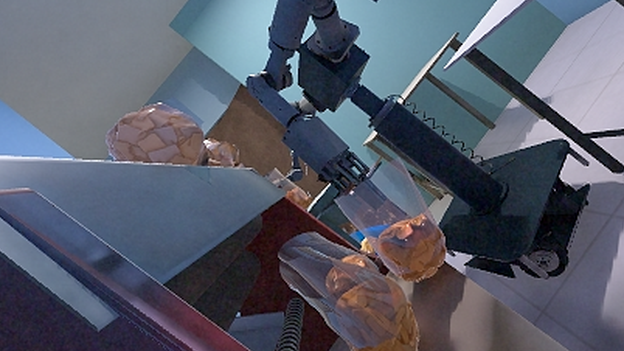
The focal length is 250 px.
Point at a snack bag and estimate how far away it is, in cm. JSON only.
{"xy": [391, 207], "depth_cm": 41.9}
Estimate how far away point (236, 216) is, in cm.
28.6
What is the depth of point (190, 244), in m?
0.18
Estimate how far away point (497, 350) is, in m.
0.28
